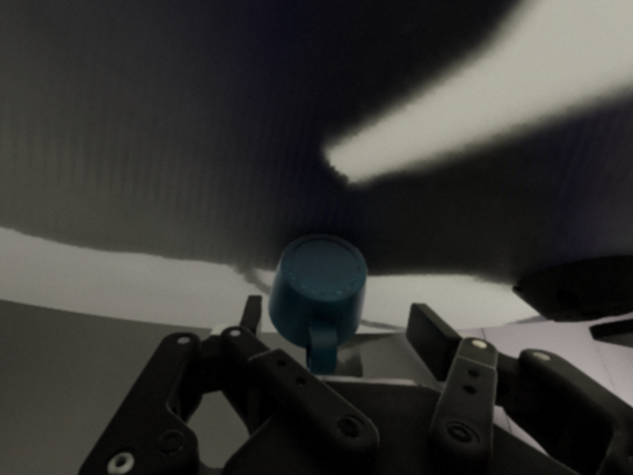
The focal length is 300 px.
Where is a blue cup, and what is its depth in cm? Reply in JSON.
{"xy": [313, 315], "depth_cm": 14.7}
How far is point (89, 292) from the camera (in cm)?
26.6
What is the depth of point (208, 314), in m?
0.319
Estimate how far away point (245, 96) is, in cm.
9.6
